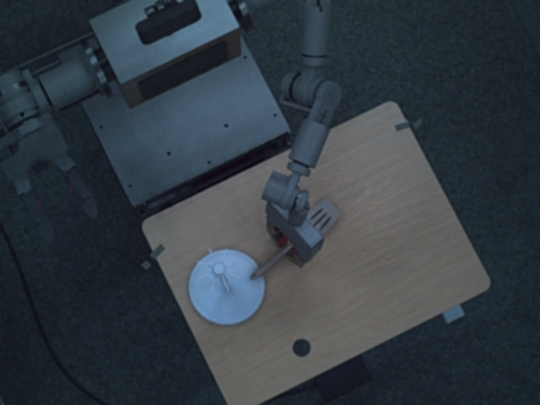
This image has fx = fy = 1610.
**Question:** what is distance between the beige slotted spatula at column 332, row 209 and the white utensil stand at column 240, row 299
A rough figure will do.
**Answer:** around 35cm

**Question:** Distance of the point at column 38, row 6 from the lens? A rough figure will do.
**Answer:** around 523cm

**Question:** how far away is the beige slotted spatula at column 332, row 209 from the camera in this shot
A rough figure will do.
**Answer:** around 444cm

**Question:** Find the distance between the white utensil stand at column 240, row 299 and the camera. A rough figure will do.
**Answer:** around 441cm

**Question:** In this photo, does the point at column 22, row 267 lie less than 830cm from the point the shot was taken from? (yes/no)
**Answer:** yes

